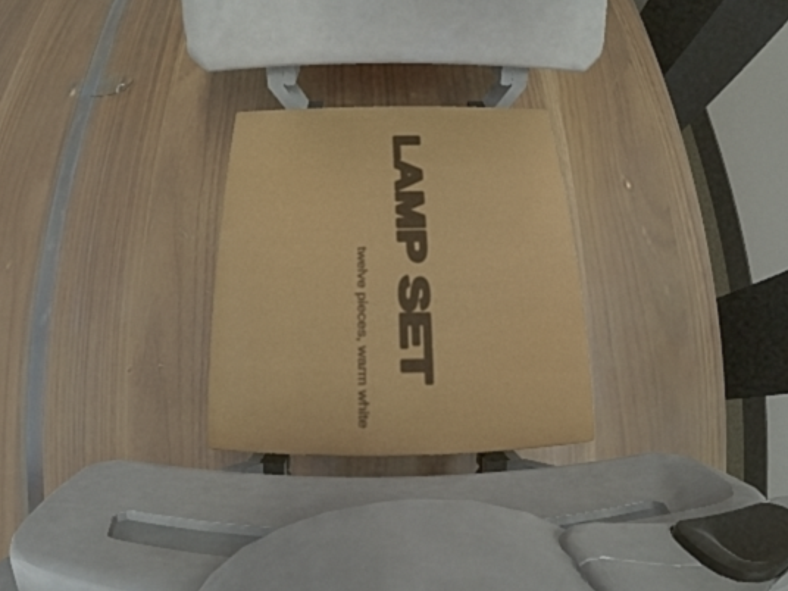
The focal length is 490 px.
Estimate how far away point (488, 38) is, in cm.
20.3
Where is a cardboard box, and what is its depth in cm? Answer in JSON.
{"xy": [353, 346], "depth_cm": 18.0}
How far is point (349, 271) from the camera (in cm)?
19.0
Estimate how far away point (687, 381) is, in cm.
26.5
